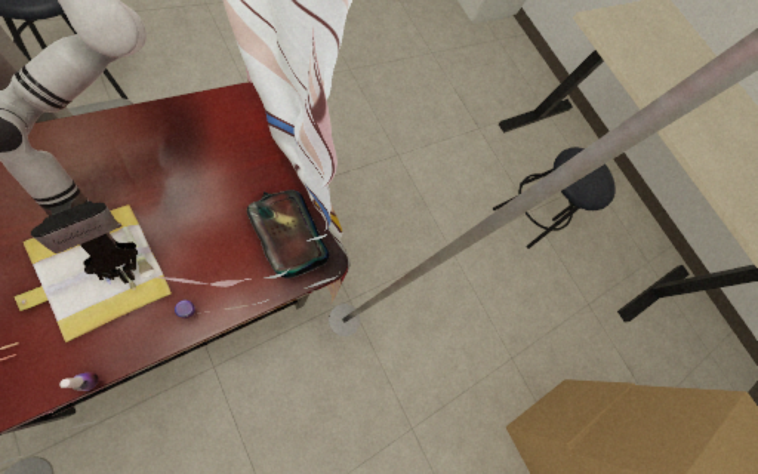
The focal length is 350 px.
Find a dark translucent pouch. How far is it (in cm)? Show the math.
Pixel: (295, 225)
Edges: (269, 194), (305, 272)
Span in the image = sqrt((305 - 269)^2 + (272 - 194)^2) = 86 px
Real span: about 21.0 cm
Depth = focal length * real span / span in the image = 350 * 21.0 / 86 = 85.5 cm
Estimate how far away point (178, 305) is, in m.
0.711
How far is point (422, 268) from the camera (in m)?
0.691
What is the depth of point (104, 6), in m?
0.429
